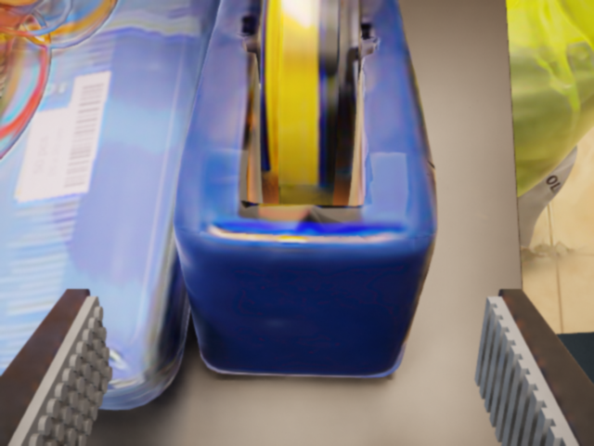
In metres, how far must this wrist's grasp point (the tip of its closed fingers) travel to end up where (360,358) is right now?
0.072

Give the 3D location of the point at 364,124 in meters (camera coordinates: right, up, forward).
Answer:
(0.017, 0.025, 0.166)

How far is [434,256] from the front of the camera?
0.251 m

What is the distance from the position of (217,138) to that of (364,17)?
0.060m

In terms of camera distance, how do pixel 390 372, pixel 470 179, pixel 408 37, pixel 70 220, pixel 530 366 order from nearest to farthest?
1. pixel 530 366
2. pixel 70 220
3. pixel 390 372
4. pixel 470 179
5. pixel 408 37

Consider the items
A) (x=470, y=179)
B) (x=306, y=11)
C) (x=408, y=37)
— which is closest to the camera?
(x=306, y=11)

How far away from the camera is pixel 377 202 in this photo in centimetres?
15.8

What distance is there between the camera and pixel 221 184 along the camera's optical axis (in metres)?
0.159

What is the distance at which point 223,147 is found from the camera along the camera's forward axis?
0.160 meters

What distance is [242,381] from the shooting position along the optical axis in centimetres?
23.6

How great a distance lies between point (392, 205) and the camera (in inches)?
6.20

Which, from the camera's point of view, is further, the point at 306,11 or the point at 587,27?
the point at 587,27

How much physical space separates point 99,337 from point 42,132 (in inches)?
3.47

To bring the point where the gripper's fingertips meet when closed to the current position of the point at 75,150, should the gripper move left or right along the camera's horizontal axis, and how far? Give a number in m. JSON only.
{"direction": "left", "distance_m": 0.066}

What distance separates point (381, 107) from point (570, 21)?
15.43 inches

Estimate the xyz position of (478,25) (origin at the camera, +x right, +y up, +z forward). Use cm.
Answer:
(7.9, 8.6, 28.5)

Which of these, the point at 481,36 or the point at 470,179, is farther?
the point at 481,36

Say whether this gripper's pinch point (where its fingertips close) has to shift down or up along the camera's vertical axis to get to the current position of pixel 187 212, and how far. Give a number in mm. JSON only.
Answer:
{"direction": "up", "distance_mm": 22}

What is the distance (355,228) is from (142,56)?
0.316ft

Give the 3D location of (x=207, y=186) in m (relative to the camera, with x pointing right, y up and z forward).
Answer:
(-0.022, 0.009, 0.158)

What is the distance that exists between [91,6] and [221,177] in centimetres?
9.3

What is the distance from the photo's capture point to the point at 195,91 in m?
0.207

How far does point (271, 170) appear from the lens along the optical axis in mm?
178

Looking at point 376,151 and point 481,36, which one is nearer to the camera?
point 376,151

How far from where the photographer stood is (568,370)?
0.369 feet

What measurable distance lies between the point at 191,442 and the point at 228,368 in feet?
0.100

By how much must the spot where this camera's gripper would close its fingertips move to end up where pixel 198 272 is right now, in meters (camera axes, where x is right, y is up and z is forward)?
(-0.025, 0.007, 0.019)
